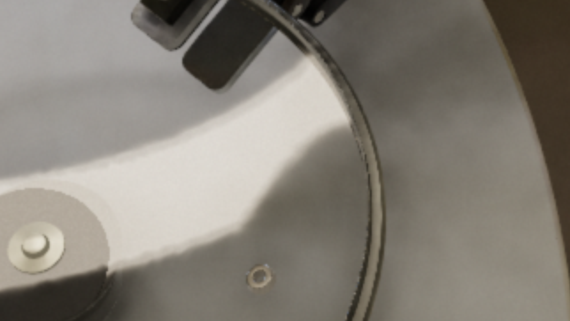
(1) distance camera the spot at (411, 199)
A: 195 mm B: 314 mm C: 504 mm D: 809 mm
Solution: C
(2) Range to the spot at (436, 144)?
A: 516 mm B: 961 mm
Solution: A
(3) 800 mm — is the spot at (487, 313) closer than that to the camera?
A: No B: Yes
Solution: B
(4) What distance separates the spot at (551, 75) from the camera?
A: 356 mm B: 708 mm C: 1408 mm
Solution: C
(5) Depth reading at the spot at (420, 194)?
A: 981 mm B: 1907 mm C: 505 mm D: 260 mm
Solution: C
